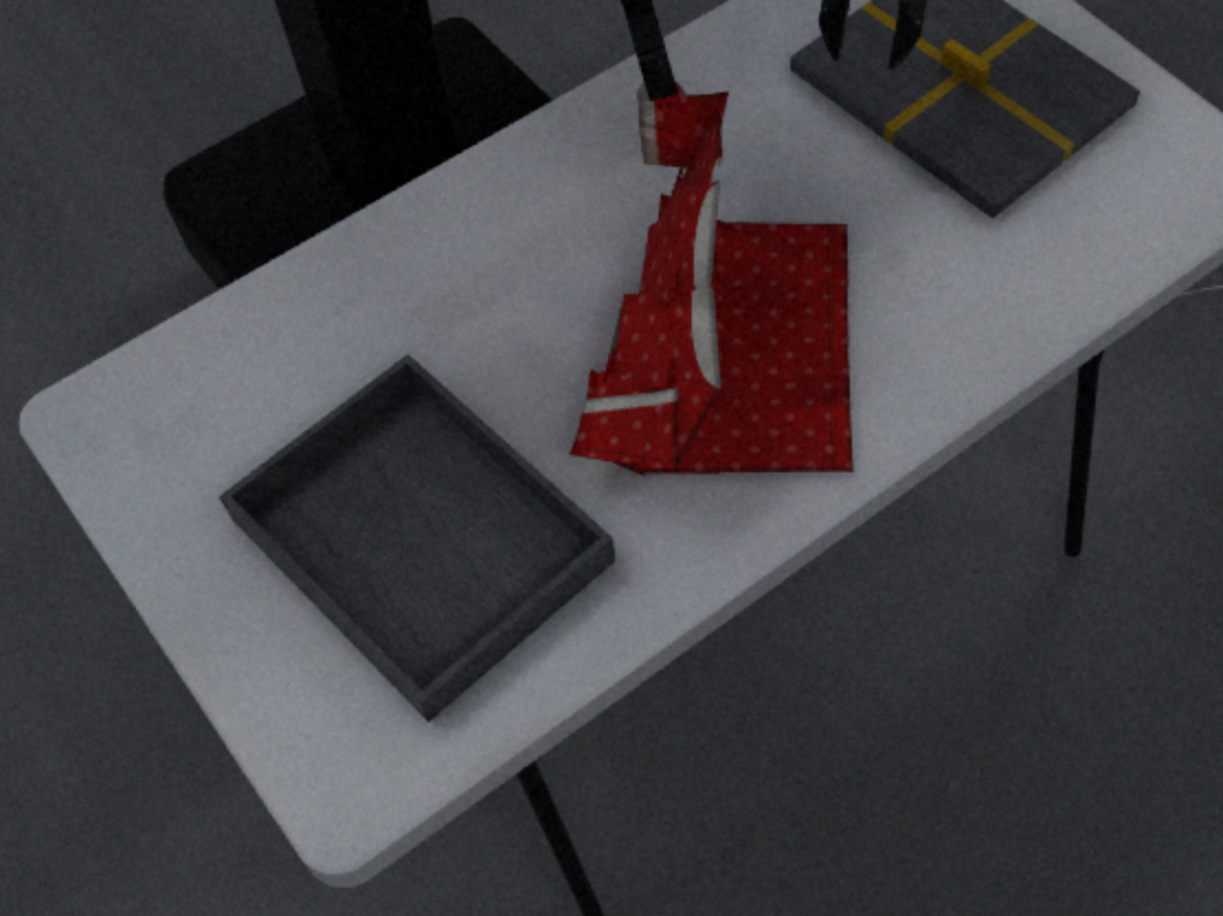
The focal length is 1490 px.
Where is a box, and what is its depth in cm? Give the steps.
Pixel: (380, 554)
Edges: (325, 617), (506, 441)
Size in pixels = sqrt((506 - 325)**2 + (617 - 441)**2) = 252 px
Actual size ~ 22.7 cm
Distance = focal length * actual size / size in pixels = 1490 * 22.7 / 252 = 134.2 cm
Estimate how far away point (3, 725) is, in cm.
208.8
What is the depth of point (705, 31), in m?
1.679
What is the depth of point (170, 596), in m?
1.340
